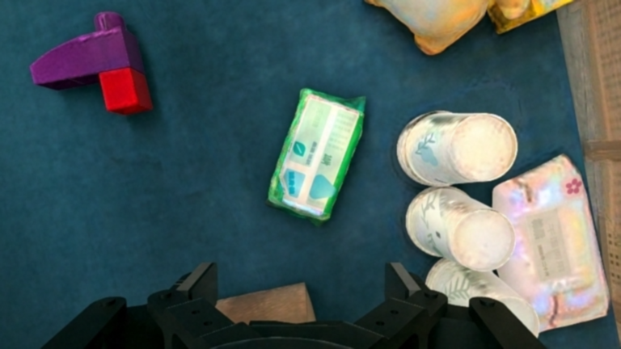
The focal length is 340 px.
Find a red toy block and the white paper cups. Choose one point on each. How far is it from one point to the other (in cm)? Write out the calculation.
Red toy block: pixel (122, 90), depth: about 33.4 cm
White paper cups: pixel (490, 247), depth: about 28.6 cm
Difference in the image plane: about 36.1 cm
Depth difference = 33.4 - 28.6 = 4.8 cm
Total distance = sqrt(difference in the image plane^2 + depth difference^2) = sqrt(36.1^2 + 4.8^2) = 36.4 cm
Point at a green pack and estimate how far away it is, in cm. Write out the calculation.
Pixel: (314, 150)
Edges: (296, 216), (336, 96)
Size in pixels = sqrt((336 - 296)^2 + (216 - 96)^2) = 126 px
Real size: about 12.9 cm
Distance from the camera = focal length * real size / size in pixels = 340 * 12.9 / 126 = 34.8 cm
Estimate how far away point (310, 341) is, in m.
0.055
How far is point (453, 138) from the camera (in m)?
0.271
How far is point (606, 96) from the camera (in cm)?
101.8
